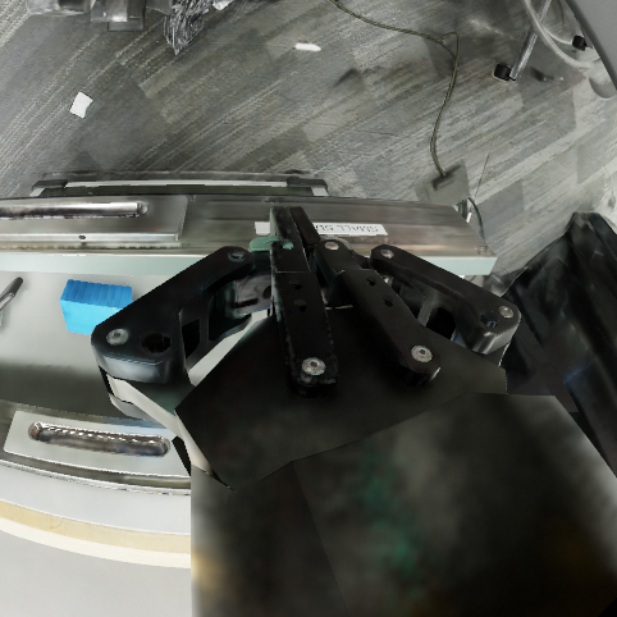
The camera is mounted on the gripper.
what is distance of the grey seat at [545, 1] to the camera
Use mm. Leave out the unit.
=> 513
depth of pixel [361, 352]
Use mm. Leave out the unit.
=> 85
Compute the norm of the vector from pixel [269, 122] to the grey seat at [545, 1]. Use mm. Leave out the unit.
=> 861
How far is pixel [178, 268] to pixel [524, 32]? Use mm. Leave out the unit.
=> 1206
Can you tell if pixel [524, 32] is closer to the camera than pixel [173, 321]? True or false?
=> False
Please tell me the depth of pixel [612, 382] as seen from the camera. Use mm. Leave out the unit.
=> 968
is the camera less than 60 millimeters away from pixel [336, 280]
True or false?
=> False
